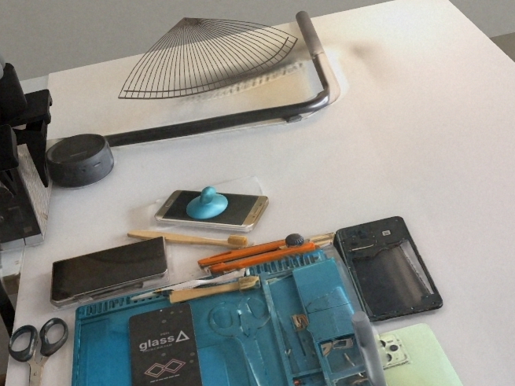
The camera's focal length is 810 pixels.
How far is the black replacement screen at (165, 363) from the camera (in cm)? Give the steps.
Actual size ≈ 7.2 cm
Edges: (130, 369), (198, 359)
Apparent size = √((198 - 130)² + (369 - 359)²) = 69 px
Distance from the camera = focal length × actual size / apparent size = 810 × 7.2 / 69 = 84.5 cm
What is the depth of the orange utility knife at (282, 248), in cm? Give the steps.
Actual size ≈ 16.5 cm
Edges: (201, 271), (334, 235)
Apparent size = √((334 - 201)² + (271 - 235)²) = 138 px
Distance from the camera = focal length × actual size / apparent size = 810 × 16.5 / 138 = 96.8 cm
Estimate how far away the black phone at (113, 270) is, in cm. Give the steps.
Actual size ≈ 14.1 cm
Edges: (51, 286), (167, 258)
Apparent size = √((167 - 51)² + (286 - 258)²) = 119 px
Distance from the camera = focal length × actual size / apparent size = 810 × 14.1 / 119 = 96.0 cm
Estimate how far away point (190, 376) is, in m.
0.81
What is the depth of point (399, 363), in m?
0.79
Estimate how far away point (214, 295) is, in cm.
91.7
